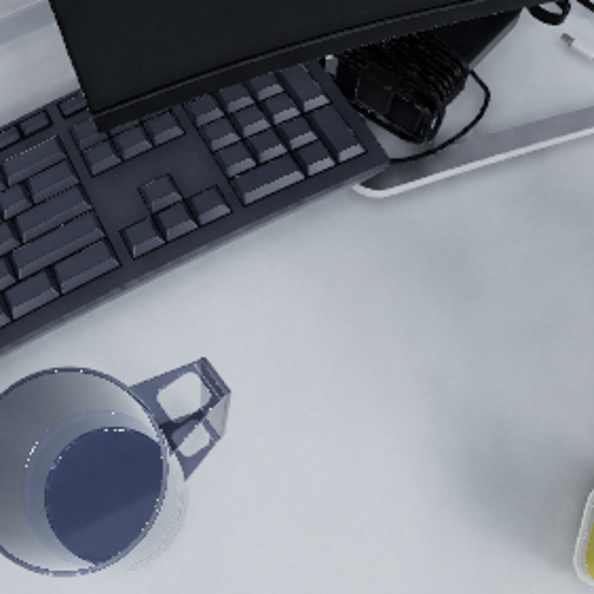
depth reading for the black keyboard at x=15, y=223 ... 13 inches
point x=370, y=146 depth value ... 14 inches
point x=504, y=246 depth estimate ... 15 inches
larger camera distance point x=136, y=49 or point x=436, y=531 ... Point x=436, y=531
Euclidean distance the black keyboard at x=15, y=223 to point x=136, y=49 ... 5 inches
